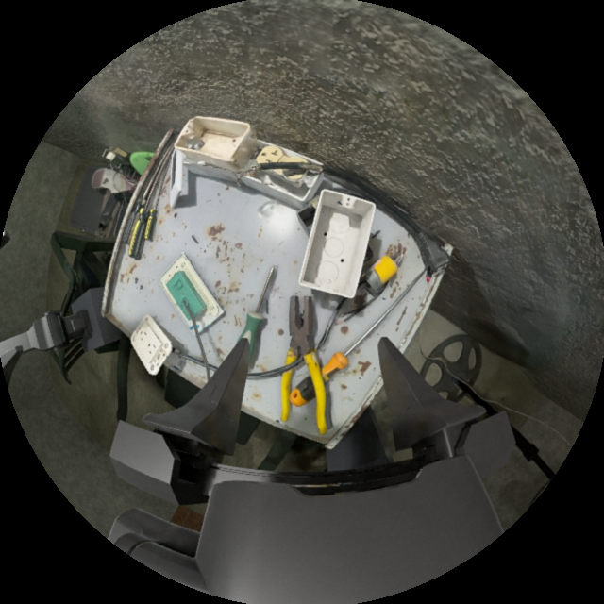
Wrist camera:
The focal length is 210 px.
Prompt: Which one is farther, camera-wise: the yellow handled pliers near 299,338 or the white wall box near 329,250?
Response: the yellow handled pliers

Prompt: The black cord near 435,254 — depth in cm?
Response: 24.2 cm

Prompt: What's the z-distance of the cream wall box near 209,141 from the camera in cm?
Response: 22.6 cm

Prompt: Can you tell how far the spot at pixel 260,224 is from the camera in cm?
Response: 29.4 cm

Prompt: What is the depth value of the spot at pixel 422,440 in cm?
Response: 8.0 cm

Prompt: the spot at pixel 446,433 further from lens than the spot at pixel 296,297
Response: nope

